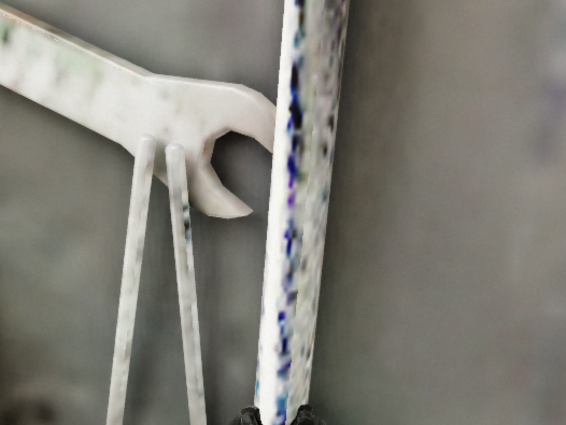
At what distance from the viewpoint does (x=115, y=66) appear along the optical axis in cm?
9.4

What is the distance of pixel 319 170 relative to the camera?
82 millimetres

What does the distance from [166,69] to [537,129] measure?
0.162 feet

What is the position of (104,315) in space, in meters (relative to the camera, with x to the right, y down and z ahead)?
(-0.028, 0.016, 0.110)

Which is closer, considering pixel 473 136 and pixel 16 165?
pixel 473 136

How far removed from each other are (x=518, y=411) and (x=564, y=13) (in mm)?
50

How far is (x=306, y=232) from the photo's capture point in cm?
8.3

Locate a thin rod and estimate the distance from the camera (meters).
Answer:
(178,212), 0.093 meters

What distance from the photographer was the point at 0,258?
115mm

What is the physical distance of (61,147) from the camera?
105 mm

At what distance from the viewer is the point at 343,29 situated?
0.081 metres

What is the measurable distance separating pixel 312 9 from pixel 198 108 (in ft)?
0.075

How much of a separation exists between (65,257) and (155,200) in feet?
0.065

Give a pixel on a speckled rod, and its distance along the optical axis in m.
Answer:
[294,167], 0.080 m

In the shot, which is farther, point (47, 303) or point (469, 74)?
point (47, 303)

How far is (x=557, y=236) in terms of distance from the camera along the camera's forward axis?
0.084 metres

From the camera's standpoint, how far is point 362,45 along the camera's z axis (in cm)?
8.6

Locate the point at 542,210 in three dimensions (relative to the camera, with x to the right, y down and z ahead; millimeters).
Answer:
(32, 0, 84)
